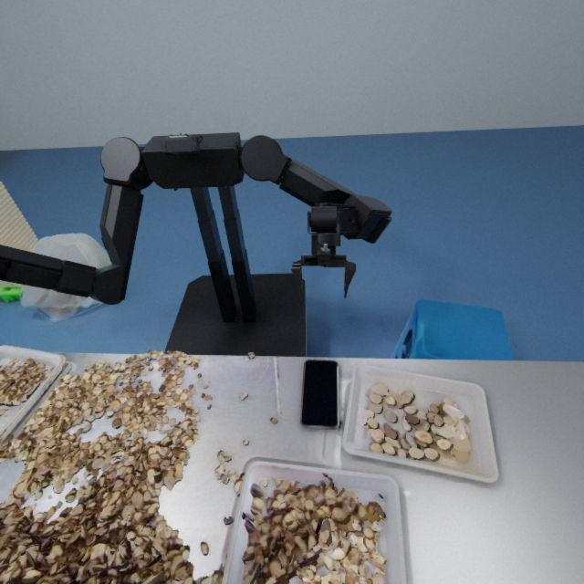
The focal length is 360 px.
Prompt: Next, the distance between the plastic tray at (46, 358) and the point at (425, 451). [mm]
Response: 881

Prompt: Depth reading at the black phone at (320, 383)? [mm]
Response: 786

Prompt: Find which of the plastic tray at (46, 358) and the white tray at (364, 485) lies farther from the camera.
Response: plastic tray

